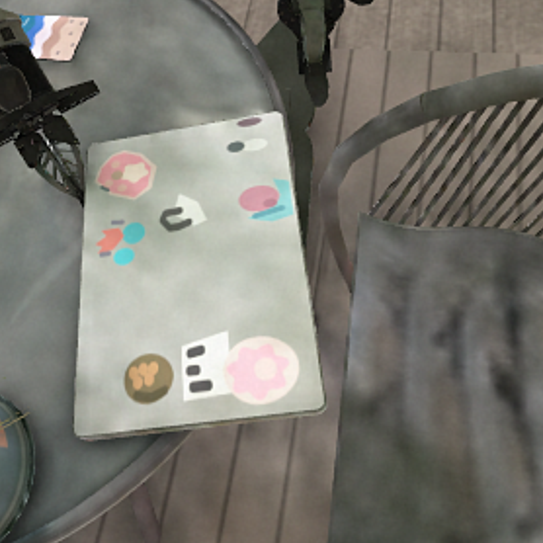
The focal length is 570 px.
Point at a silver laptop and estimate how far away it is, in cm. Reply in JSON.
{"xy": [186, 272], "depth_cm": 54.6}
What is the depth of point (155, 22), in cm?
74.5
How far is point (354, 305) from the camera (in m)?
0.845
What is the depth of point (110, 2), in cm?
77.6
